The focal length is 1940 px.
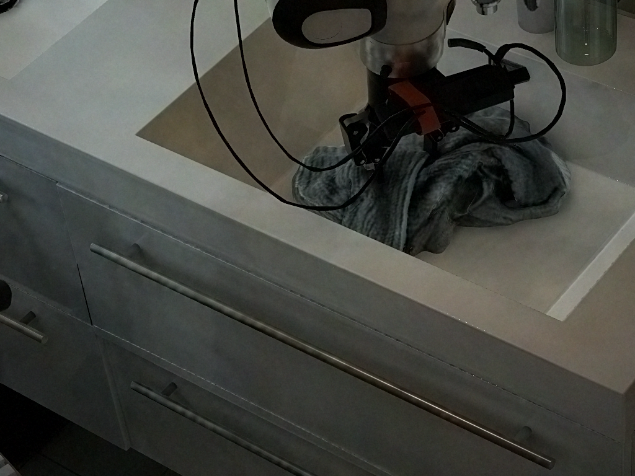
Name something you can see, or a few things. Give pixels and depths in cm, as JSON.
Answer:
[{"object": "drawer", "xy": [480, 419], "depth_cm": 196.5}]

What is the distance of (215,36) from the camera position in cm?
225.3

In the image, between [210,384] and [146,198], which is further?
[210,384]

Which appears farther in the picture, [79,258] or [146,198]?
[79,258]

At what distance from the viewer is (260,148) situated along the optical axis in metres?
2.24

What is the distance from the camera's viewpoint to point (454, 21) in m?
2.23

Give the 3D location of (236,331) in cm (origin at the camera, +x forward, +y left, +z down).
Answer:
(215.9, 9.0, 10.4)

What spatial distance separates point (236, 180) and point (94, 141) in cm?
18.1

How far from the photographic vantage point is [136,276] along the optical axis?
2.22m

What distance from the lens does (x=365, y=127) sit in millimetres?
2051

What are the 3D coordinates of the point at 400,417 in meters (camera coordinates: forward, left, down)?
(2.058, -0.088, 0.191)

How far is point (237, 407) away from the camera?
2.28 metres

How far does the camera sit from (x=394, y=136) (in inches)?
76.79

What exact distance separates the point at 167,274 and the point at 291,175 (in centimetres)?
19.3

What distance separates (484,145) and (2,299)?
2.378 ft

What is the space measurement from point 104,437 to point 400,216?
2.076 ft

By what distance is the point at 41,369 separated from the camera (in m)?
2.54
